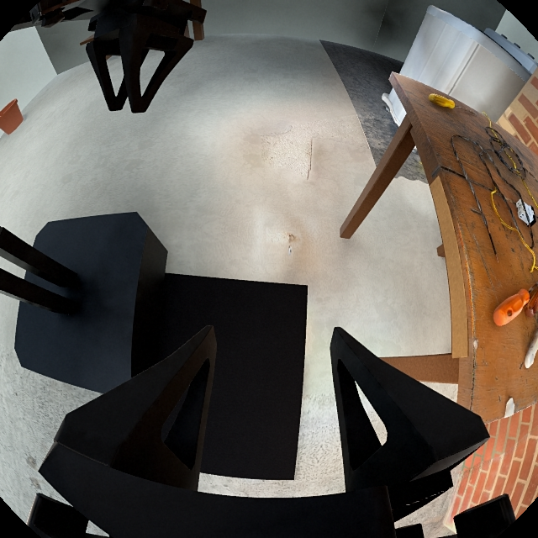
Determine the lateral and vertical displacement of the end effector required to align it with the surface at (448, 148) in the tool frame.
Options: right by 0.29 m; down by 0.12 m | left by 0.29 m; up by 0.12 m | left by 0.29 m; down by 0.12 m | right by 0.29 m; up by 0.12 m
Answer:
right by 0.29 m; up by 0.12 m
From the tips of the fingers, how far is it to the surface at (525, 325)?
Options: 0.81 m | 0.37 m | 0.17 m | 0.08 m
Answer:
0.37 m
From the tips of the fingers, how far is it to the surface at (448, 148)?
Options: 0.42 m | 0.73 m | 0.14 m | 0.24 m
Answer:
0.42 m
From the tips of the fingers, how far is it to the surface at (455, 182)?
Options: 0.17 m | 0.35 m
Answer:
0.35 m
